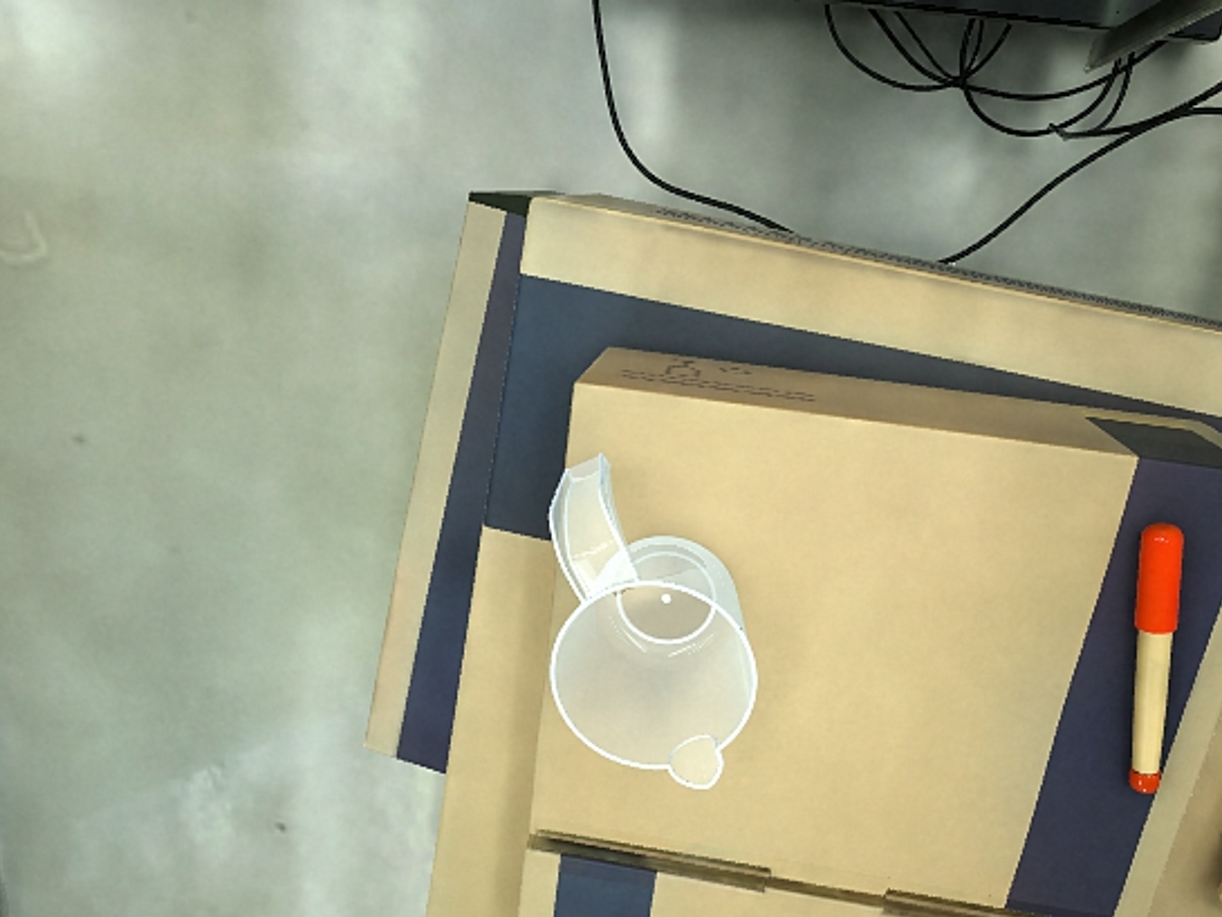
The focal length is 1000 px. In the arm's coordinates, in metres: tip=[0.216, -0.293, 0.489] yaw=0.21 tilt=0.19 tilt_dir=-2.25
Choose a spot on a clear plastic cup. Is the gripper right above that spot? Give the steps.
Clear plastic cup: at (640, 702)
Going straight down, the gripper lands at: (747, 265)
Offset right in the image ≈ -0.036 m
Offset up in the image ≈ -0.180 m
Image right, in the arm's axes = (cos(yaw), sin(yaw)) = (cos(0.21), sin(0.21)) = (0.978, 0.208)
Image up, in the arm's axes = (-sin(yaw), cos(yaw)) = (-0.208, 0.978)
Move = offset right * image right + offset up * image up = -0.036 * (0.978, 0.208) + (-0.180) * (-0.208, 0.978) = (0.002, -0.184) m
New position = tip + move = (0.216, -0.293) + (0.002, -0.184) = (0.218, -0.477) m
Distance to move = sqrt(0.002^2 + (-0.184)^2) = 0.184 m
Lined up (within 0.02 m)? 0.184 >= 0.02, so no
